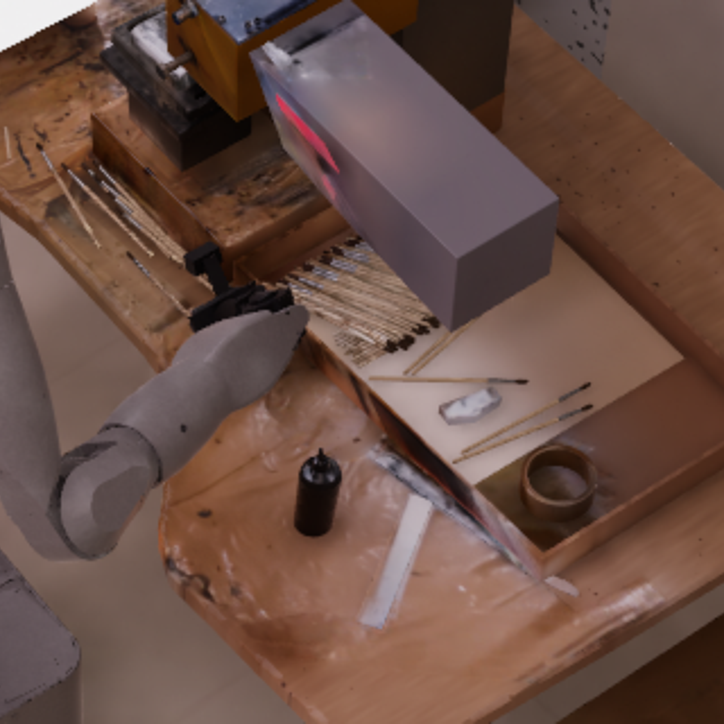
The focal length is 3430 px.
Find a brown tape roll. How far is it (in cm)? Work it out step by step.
Position in the image: (557, 458)
Edge pixels: (557, 443), (557, 522)
Size in the image = 522 - 443 = 79 px
Actual size ≈ 10.3 cm
Depth = focal length × actual size / size in the image = 3430 × 10.3 / 79 = 447.2 cm
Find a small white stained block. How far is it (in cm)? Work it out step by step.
Position in the image: (487, 401)
Edge pixels: (443, 418), (501, 397)
Size in the image = √((501 - 443)² + (418 - 397)²) = 62 px
Actual size ≈ 8.1 cm
Depth = focal length × actual size / size in the image = 3430 × 8.1 / 62 = 448.1 cm
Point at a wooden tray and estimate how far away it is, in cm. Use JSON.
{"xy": [684, 442], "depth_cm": 433.2}
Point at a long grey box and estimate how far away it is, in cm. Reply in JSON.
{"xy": [360, 75], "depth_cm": 407.1}
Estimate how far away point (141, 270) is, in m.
4.497
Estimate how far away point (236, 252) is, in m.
4.443
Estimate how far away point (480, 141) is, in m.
4.008
